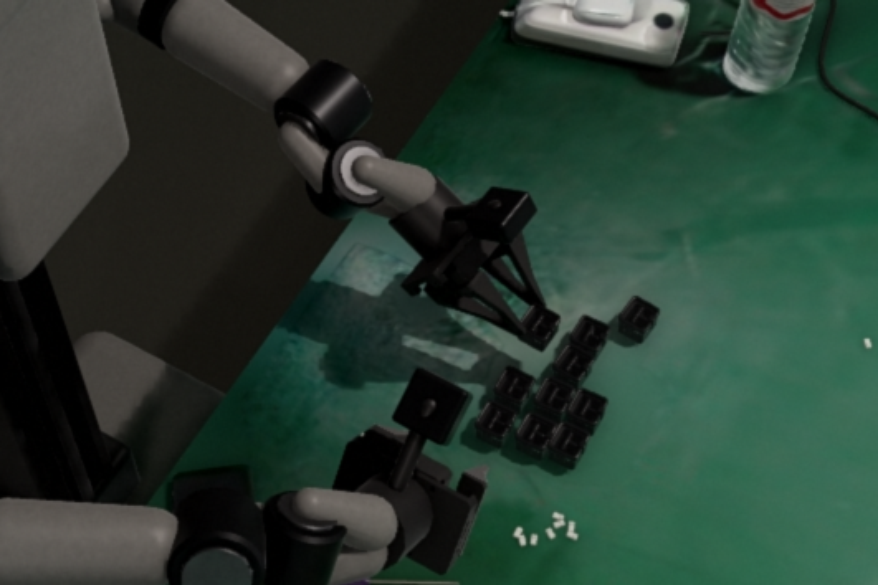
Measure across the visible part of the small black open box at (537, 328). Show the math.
Real size ≈ 3.6 cm
Edge pixels: (527, 345), (549, 309)
Apparent size = √((549 - 527)² + (345 - 309)²) = 42 px
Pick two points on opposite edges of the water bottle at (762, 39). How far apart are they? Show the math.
Real size ≈ 6.5 cm
Edge pixels: (732, 31), (800, 51)
Apparent size = √((800 - 732)² + (51 - 31)²) = 71 px
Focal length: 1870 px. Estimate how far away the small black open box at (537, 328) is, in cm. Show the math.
Depth = focal length · real size / apparent size = 1870 · 3.6 / 42 = 160.3 cm
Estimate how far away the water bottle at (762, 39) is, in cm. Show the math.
Depth = focal length · real size / apparent size = 1870 · 6.5 / 71 = 171.2 cm
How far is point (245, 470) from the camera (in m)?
1.59
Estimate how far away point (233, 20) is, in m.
1.53
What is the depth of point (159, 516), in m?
1.21
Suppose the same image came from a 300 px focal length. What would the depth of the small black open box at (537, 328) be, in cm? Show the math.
Depth = focal length · real size / apparent size = 300 · 3.6 / 42 = 25.7 cm
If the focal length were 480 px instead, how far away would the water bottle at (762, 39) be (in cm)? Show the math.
Depth = focal length · real size / apparent size = 480 · 6.5 / 71 = 43.9 cm
